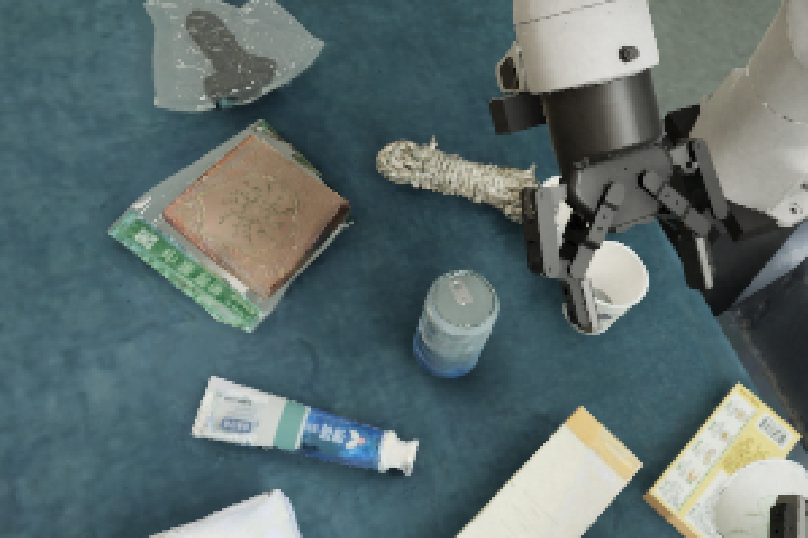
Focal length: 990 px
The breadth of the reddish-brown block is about 7.3 inches.
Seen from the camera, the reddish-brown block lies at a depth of 38.8 inches.
